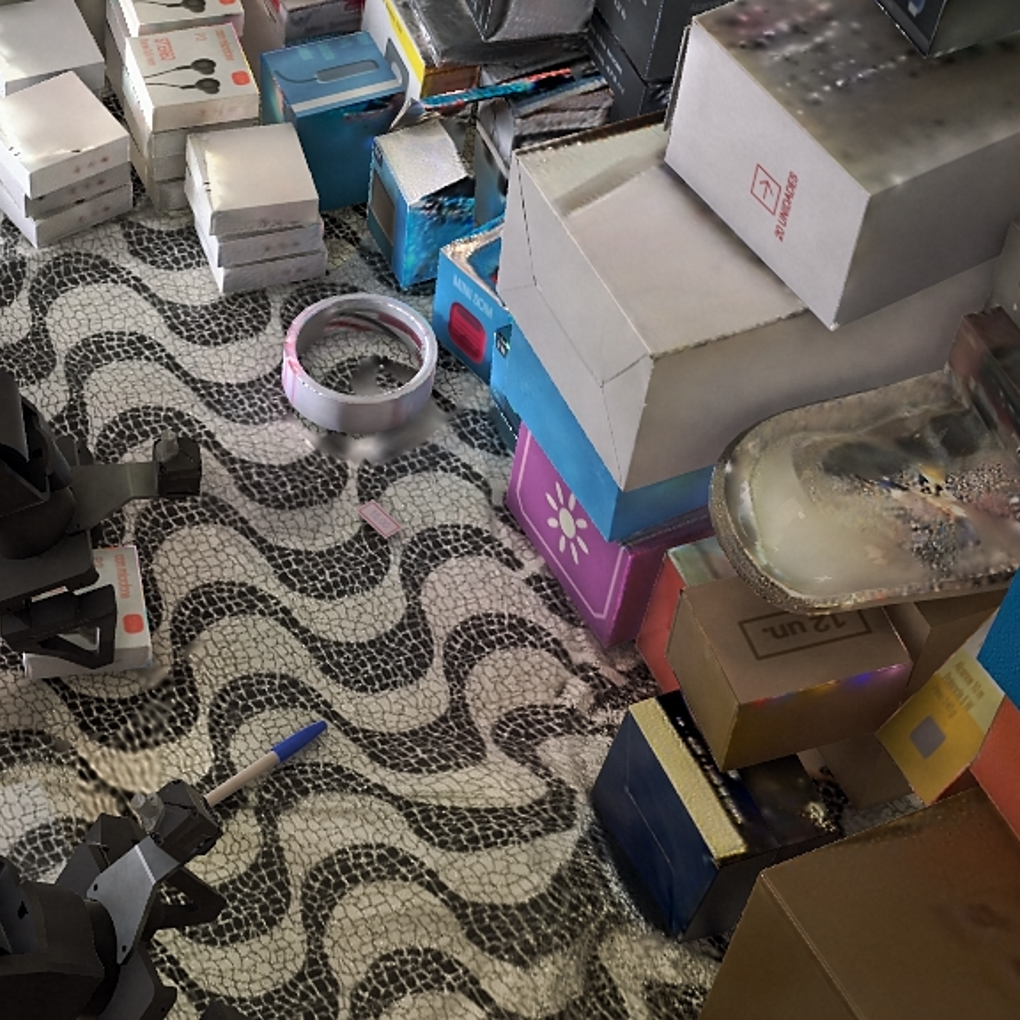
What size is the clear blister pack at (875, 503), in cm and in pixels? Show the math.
Actual size: about 17.0 cm
Opposite edges: (719, 543), (1018, 467)
Apparent size = sqrt((1018 - 719)^2 + (543 - 467)^2) = 309 px
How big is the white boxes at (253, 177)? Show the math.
Actual size: about 7.6 cm
Opposite edges: (194, 185), (309, 171)
Apparent size = sqrt((309 - 194)^2 + (185 - 171)^2) = 116 px
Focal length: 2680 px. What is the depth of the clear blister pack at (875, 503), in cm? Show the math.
Depth = focal length * actual size / apparent size = 2680 * 17.0 / 309 = 147.4 cm
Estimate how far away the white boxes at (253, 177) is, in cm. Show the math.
Depth = focal length * actual size / apparent size = 2680 * 7.6 / 116 = 175.6 cm
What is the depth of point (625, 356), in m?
1.414
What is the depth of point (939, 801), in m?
1.390
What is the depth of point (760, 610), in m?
1.447
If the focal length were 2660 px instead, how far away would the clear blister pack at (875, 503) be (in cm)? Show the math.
Depth = focal length * actual size / apparent size = 2660 * 17.0 / 309 = 146.3 cm
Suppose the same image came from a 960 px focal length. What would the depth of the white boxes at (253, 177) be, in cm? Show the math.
Depth = focal length * actual size / apparent size = 960 * 7.6 / 116 = 62.9 cm
